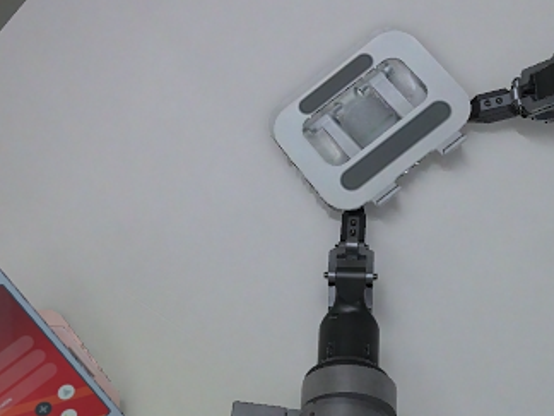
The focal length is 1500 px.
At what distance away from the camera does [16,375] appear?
3.878ft

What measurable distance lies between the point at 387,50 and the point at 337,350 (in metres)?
0.287

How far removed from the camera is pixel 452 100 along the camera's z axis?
1.274 meters

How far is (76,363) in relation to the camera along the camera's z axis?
119.9 centimetres

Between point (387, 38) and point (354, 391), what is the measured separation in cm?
34.0

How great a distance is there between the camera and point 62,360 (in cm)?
119.3

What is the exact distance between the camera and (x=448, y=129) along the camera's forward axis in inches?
49.77

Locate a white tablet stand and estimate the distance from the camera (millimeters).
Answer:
(388, 84), 1296 millimeters

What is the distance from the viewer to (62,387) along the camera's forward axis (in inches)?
47.39

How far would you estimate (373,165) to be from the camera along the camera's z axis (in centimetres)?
126.4

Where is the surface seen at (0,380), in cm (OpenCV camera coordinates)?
(-21.8, 13.6, 117.8)

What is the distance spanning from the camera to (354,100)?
4.282ft

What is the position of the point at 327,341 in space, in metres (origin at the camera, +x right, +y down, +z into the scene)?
(0.040, 0.105, 1.180)
